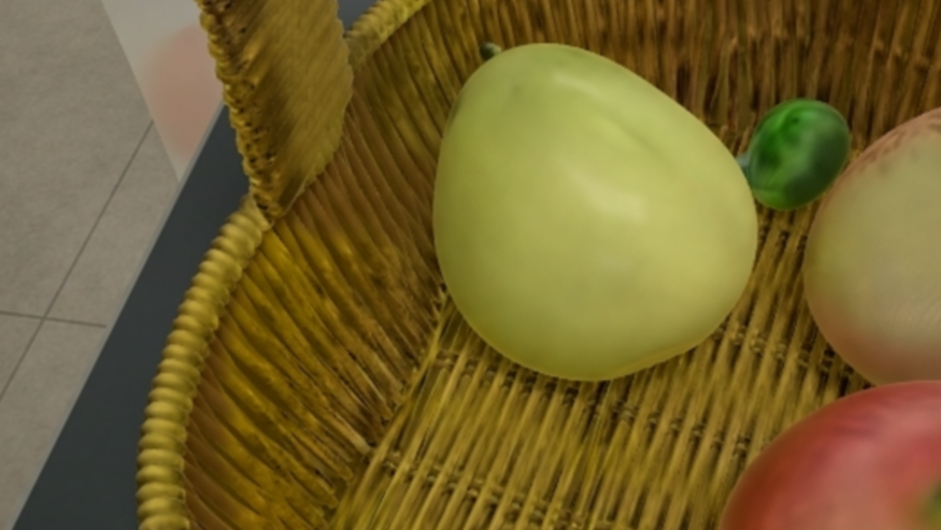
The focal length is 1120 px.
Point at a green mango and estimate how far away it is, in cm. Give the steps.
Location: (584, 280)
Opposite edges: (440, 153), (740, 294)
Size in pixels = sqrt((740 - 440)**2 + (294 - 153)**2) = 331 px
Physical size ~ 8.1 cm
Distance from the camera = focal length * physical size / size in pixels = 1120 * 8.1 / 331 = 27.4 cm
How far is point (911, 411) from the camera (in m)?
0.20
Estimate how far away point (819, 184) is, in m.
0.31
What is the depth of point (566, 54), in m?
0.28
